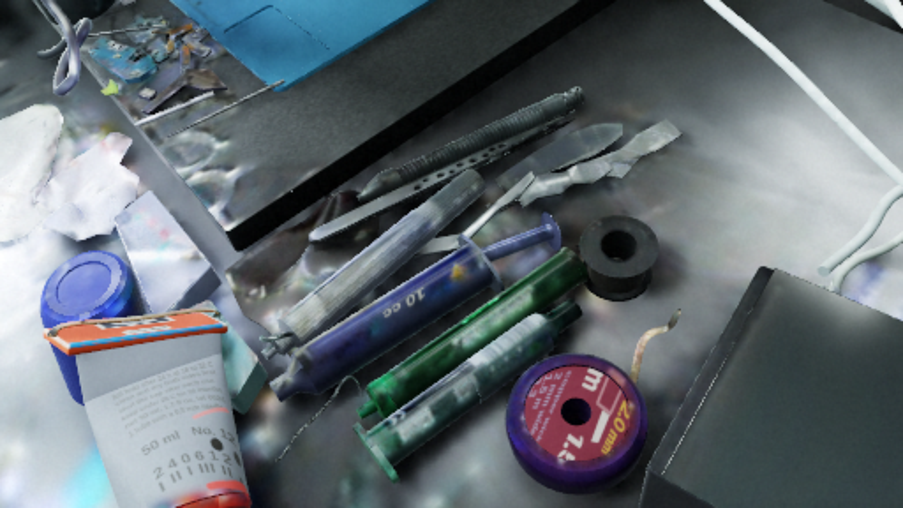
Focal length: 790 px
Query: How wide is the black spool at (616, 246), so I know how far to open the claw?
Result: 3 cm
Query: From the camera, how far is the small silvery box?
Result: 33 cm
Query: Give the true size of the green syringe at (427, 418) along its longest axis.
Result: 9 cm
